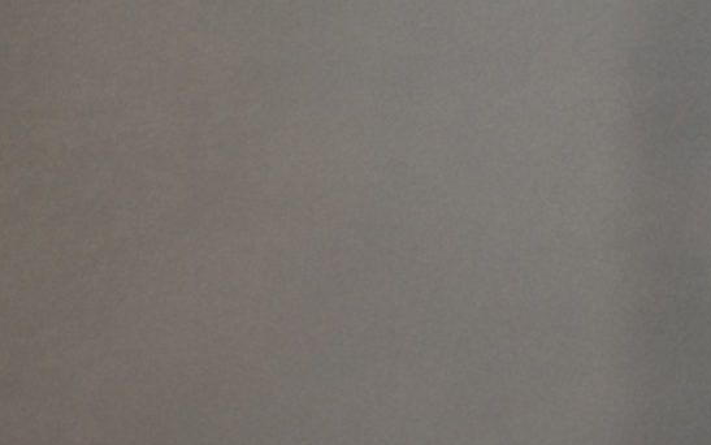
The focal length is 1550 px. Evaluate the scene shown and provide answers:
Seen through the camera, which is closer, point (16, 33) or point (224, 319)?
point (224, 319)

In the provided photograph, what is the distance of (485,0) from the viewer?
0.860 metres

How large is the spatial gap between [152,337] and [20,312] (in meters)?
0.079

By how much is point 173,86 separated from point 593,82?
0.784 feet

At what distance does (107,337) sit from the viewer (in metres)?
0.801

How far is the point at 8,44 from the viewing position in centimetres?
93.5

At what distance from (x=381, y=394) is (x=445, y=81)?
0.614 ft

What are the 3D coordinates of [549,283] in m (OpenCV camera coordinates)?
(0.094, 0.029, 0.751)

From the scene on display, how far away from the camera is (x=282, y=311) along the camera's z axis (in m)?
0.782

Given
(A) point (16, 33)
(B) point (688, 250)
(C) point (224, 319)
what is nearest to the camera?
(B) point (688, 250)

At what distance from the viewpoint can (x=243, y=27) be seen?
895 millimetres

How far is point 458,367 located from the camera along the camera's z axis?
739 mm

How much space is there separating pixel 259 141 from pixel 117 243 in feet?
0.304

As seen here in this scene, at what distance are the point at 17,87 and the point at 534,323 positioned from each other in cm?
35.3

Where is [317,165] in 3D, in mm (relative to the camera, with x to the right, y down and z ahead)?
(-20, -30, 826)

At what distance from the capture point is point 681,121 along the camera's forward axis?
2.567 feet

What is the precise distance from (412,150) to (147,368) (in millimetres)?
176

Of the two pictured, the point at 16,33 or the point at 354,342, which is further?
the point at 16,33

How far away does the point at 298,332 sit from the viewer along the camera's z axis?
0.773 m

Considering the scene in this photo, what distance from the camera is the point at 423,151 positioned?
81.4cm

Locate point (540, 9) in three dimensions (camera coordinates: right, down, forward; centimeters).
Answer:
(10.1, -11.7, 84.7)

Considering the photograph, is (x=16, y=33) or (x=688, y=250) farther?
(x=16, y=33)

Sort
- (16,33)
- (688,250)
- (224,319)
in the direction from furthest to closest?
(16,33), (224,319), (688,250)
